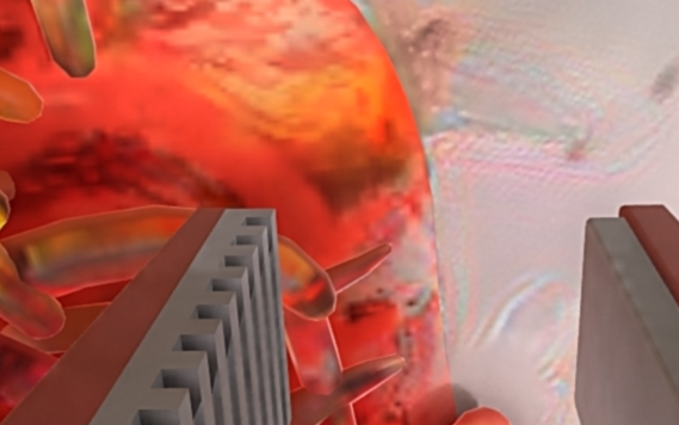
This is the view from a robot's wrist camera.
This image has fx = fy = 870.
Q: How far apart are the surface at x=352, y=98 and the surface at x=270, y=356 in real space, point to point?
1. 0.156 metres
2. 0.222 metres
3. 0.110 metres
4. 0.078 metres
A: 4
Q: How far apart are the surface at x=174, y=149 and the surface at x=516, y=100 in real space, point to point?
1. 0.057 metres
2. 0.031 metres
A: 1
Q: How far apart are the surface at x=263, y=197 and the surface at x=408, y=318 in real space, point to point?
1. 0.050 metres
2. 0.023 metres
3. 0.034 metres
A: 3
